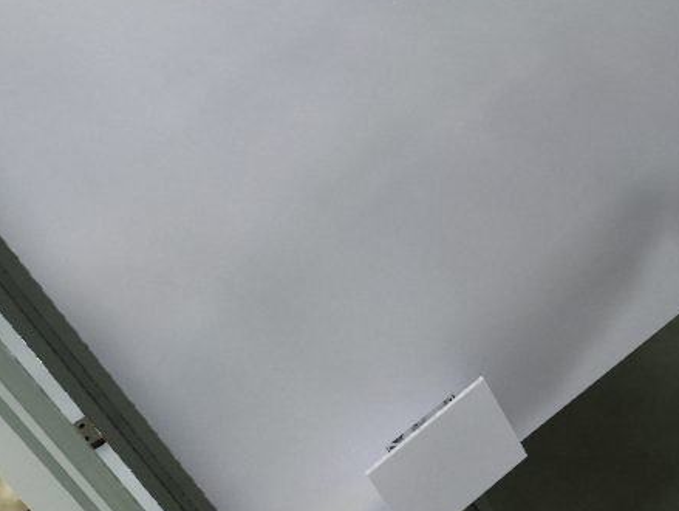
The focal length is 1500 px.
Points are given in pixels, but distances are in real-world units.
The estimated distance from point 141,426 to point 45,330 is 0.14 m.
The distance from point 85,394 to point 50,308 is 0.10 m.
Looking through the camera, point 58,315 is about 1.28 m away.
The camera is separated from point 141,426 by 1.37 m.
